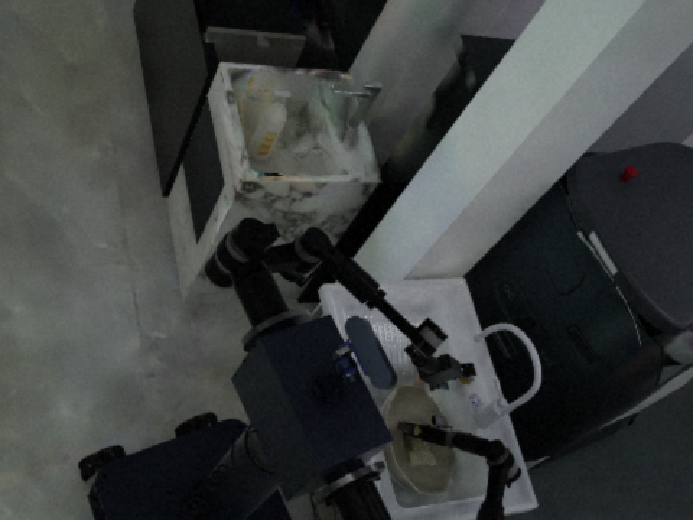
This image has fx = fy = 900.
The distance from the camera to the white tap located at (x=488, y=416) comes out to 2.5 metres.
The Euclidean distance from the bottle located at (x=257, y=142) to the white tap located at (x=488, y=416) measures 1.1 metres.
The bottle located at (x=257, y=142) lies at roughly 2.7 metres from the camera.
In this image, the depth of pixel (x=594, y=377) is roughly 2.5 metres.
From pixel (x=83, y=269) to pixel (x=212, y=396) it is 0.6 metres.
